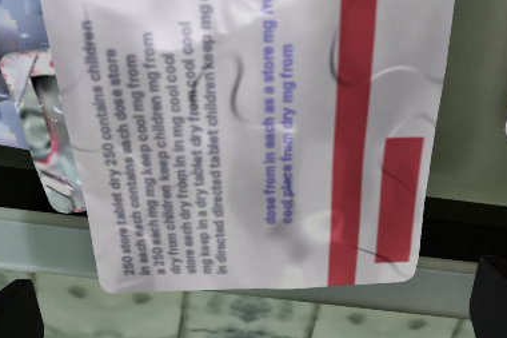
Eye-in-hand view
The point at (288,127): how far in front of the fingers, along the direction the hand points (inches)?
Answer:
0.5 inches
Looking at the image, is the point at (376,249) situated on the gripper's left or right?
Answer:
right
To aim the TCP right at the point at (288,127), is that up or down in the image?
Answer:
up
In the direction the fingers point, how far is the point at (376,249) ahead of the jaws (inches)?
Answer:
0.5 inches
